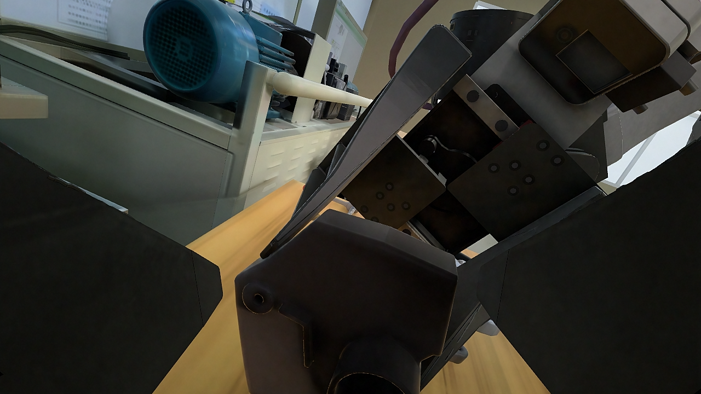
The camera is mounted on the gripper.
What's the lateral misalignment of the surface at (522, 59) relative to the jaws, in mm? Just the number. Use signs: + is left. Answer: -82
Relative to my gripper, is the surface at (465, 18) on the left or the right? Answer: right
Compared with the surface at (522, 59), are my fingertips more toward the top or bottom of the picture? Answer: bottom
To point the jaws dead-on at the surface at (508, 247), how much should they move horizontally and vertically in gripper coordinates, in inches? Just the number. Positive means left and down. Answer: (-3.0, 0.6)
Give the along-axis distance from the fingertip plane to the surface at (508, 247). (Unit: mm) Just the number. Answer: 42
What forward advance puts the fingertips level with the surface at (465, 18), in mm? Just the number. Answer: 131
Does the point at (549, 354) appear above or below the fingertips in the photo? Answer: below
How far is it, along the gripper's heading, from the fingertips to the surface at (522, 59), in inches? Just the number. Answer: 2.5
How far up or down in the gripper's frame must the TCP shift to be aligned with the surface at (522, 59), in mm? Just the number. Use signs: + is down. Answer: -73
